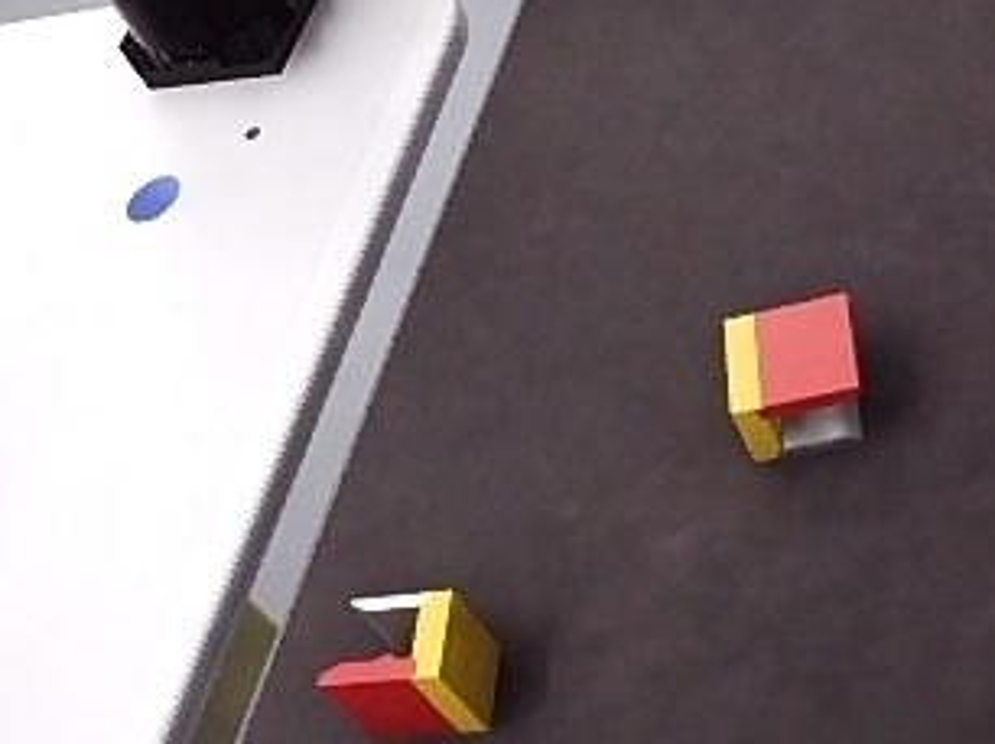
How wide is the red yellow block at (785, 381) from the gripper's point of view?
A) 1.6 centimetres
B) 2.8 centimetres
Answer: B)
